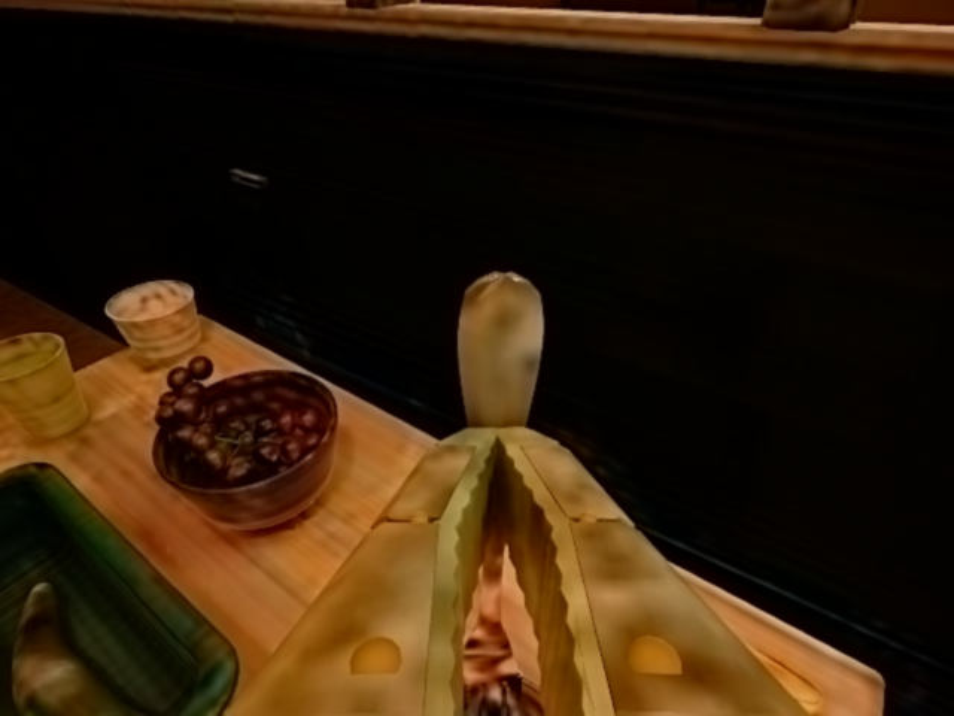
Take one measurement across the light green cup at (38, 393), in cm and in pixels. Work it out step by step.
Physical size ≈ 10.6 cm
Edge pixels: (18, 335), (54, 438)
Apparent size = √((54 - 18)² + (438 - 335)²) = 109 px
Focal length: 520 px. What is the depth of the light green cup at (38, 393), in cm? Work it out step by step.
Depth = focal length × physical size / apparent size = 520 × 10.6 / 109 = 50.6 cm
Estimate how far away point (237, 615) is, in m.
0.380
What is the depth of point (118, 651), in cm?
35.6
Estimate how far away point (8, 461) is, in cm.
49.7
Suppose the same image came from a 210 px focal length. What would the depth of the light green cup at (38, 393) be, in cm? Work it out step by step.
Depth = focal length × physical size / apparent size = 210 × 10.6 / 109 = 20.4 cm
